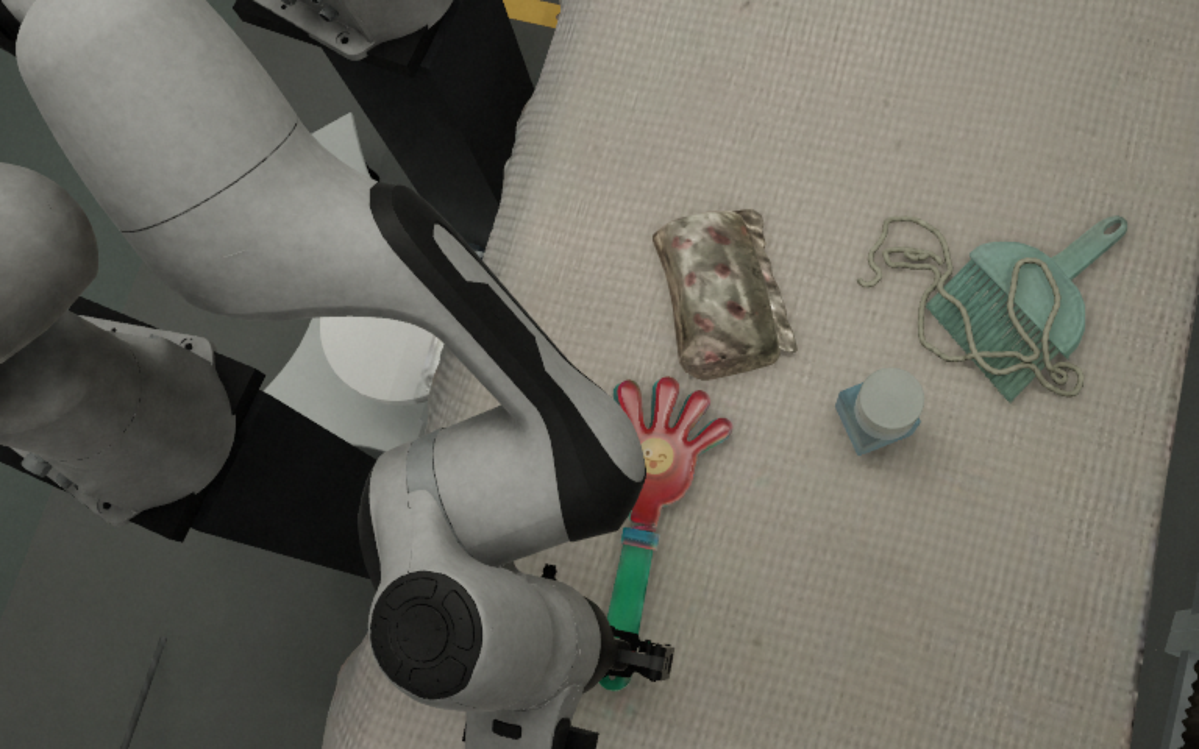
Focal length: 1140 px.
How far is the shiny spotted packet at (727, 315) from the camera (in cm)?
102.9
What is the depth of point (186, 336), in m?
1.064
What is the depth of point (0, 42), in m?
0.589
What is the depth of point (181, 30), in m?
0.538
